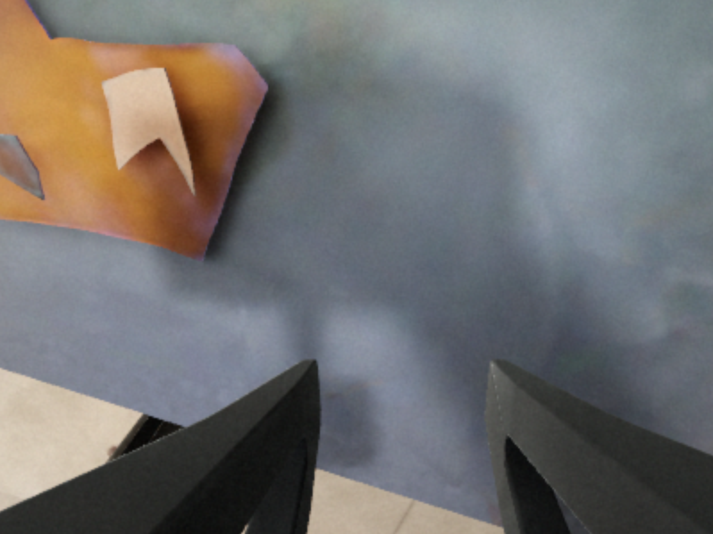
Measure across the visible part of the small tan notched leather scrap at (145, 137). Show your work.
Actual size ≈ 2.4 cm
Edge pixels: (112, 146), (182, 129)
Apparent size = sqrt((182 - 112)^2 + (146 - 129)^2) = 72 px
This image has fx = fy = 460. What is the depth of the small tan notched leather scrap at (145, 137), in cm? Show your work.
Depth = focal length * actual size / apparent size = 460 * 2.4 / 72 = 15.3 cm
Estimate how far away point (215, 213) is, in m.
0.16
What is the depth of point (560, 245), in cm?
16.7
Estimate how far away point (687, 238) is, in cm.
16.6
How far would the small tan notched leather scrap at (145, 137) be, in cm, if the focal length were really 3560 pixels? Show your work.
Depth = focal length * actual size / apparent size = 3560 * 2.4 / 72 = 118.7 cm
